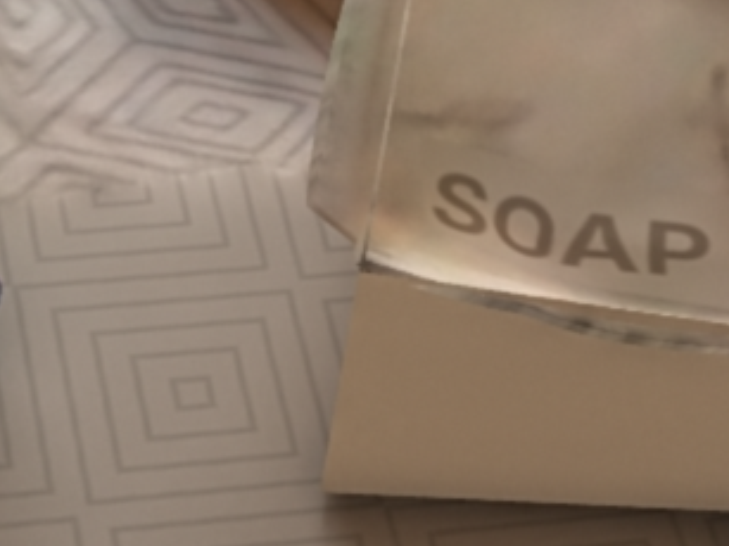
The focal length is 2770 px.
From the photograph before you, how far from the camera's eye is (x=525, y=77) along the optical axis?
64.2cm

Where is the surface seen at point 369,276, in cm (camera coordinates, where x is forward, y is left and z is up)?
(59.5, -0.1, -0.1)

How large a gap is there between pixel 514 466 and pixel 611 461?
0.023m

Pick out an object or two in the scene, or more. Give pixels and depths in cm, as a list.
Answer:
- beige open container (680,224): 63.4 cm

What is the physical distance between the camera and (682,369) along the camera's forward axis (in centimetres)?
62.2

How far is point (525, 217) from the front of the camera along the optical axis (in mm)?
625

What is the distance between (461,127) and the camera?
63.1 centimetres

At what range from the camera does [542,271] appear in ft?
2.015

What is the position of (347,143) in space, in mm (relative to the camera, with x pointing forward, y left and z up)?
(619, 4, 29)

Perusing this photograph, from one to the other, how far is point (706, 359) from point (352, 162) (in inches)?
3.55

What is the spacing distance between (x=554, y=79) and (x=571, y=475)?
0.093 meters

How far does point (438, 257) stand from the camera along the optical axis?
0.605 m

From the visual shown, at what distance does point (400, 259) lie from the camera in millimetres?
600

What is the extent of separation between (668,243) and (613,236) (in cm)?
1.3

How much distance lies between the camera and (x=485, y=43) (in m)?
0.643
